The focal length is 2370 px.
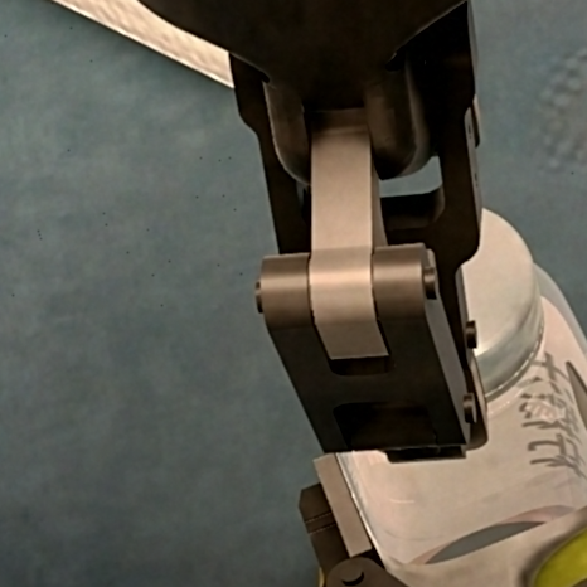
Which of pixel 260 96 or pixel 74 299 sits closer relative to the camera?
pixel 260 96

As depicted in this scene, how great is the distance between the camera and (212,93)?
0.735 metres

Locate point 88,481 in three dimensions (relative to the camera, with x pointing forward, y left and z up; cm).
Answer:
(67.0, 5.8, -5.3)

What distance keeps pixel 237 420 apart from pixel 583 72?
15.1 centimetres

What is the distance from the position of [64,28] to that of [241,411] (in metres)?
0.159

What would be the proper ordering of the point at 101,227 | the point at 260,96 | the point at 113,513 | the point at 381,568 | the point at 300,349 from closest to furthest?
the point at 300,349
the point at 260,96
the point at 381,568
the point at 113,513
the point at 101,227

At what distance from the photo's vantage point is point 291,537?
0.649 meters

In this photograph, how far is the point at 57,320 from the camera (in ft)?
2.300

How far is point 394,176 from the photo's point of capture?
1.208 ft

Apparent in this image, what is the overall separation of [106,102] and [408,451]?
1.076 feet

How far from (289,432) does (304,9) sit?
338 millimetres

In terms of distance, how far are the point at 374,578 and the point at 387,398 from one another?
0.136 metres

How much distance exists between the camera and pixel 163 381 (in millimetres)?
683

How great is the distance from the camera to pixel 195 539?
65.4 cm

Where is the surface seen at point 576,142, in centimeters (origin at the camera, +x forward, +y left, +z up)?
(70.0, -8.4, 4.5)

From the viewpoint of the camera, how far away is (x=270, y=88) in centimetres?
35.7

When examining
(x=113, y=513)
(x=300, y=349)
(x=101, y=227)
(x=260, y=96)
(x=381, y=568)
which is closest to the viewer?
(x=300, y=349)

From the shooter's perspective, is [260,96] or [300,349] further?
[260,96]

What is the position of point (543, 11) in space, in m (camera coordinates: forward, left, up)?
(0.728, -0.077, 0.087)

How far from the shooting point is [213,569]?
64.8 cm

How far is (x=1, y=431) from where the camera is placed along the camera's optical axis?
0.684 meters

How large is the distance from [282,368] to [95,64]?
133mm
